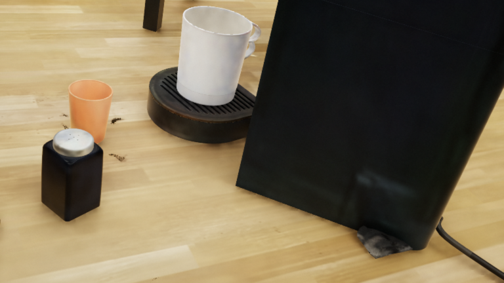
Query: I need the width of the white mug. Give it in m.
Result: 0.068 metres
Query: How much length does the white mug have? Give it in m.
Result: 0.106 metres
